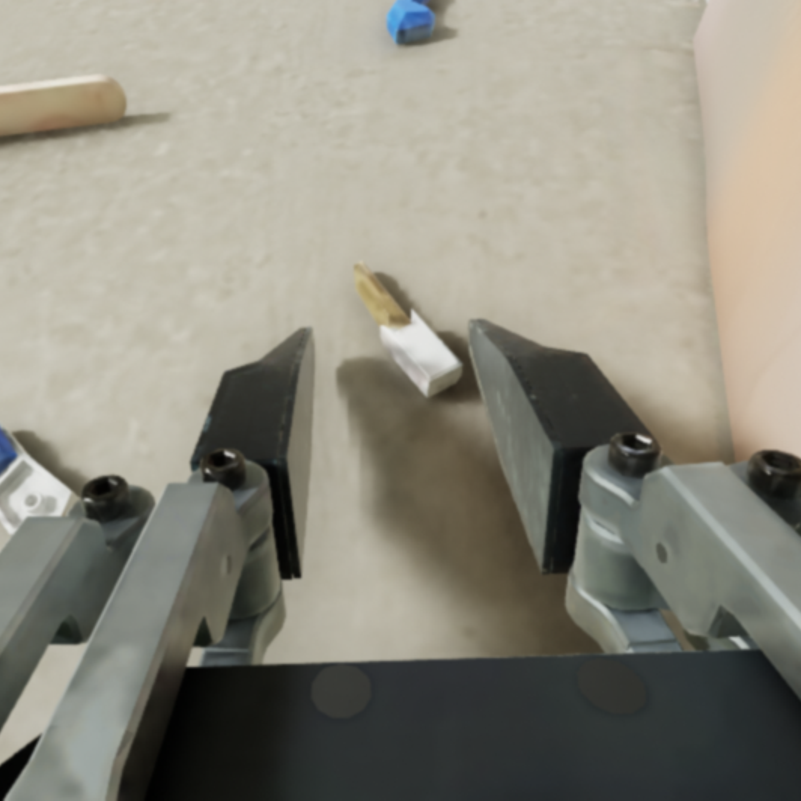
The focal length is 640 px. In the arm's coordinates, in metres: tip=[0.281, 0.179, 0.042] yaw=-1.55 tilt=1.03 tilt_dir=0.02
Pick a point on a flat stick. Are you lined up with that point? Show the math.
Flat stick: at (104, 104)
Where the gripper would land if it went straight down: (390, 352)
Offset right in the picture ≈ -0.079 m
Offset up in the picture ≈ 0.092 m
Picture right, in the arm's axes = (cos(yaw), sin(yaw)) = (cos(-1.55), sin(-1.55)) = (0.021, -1.000)
Picture up, in the arm's axes = (-sin(yaw), cos(yaw)) = (1.000, 0.021)
Move = offset right × picture right + offset up × picture up = -0.079 × (0.021, -1.000) + 0.092 × (1.000, 0.021) = (0.090, 0.081) m
New position = tip + move = (0.281, 0.179) + (0.090, 0.081) = (0.371, 0.260) m
Distance to move = √(0.090² + 0.081²) = 0.121 m
Lined up (within 0.02 m)? 0.121 ≥ 0.02, so no
